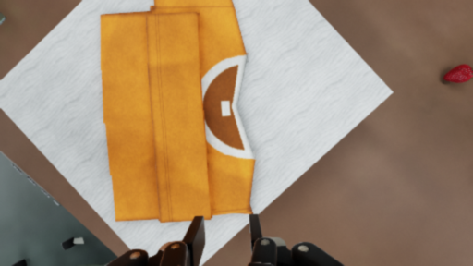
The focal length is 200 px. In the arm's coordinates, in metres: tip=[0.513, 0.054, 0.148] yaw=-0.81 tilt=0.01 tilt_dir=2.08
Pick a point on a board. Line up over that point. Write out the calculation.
Board: pixel (309, 114)
Where the gripper would land: (233, 181)
Gap right in the picture ~ 0.116 m
Gap up in the picture ~ 0.091 m
Picture right, in the arm's axes = (cos(yaw), sin(yaw)) = (cos(-0.81), sin(-0.81)) = (0.689, -0.724)
Picture up, in the arm's axes = (-sin(yaw), cos(yaw)) = (0.724, 0.689)
Move = gap right * picture right + gap up * picture up = 0.116 * (0.689, -0.724) + 0.091 * (0.724, 0.689) = (0.146, -0.021) m
Target = tip + move = (0.513, 0.054) + (0.146, -0.021) = (0.659, 0.033) m
Distance to move = sqrt(0.146**2 + (-0.021)**2) = 0.148 m
Lined up already (within 0.02 m)? 0.148 >= 0.02, so no
